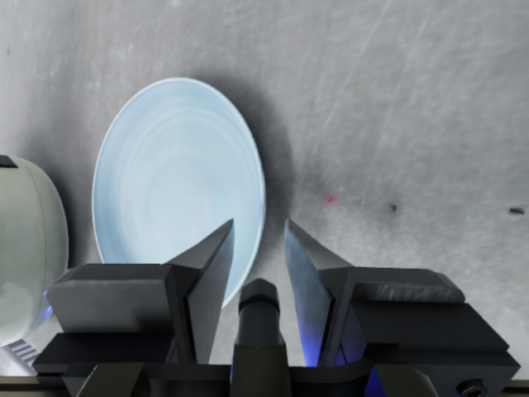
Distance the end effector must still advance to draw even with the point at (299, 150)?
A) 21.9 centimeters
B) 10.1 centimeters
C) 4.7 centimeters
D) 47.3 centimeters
C)
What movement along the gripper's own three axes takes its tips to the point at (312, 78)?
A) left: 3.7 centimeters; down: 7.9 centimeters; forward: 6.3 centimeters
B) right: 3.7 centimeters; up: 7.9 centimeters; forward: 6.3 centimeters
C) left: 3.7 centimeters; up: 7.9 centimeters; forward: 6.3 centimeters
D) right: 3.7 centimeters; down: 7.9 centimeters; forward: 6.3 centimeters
B)
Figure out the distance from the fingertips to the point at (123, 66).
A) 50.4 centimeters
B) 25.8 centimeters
B)
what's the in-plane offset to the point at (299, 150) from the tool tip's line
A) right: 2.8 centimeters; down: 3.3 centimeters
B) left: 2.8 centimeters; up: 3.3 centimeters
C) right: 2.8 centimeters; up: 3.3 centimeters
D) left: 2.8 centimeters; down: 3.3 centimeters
C)
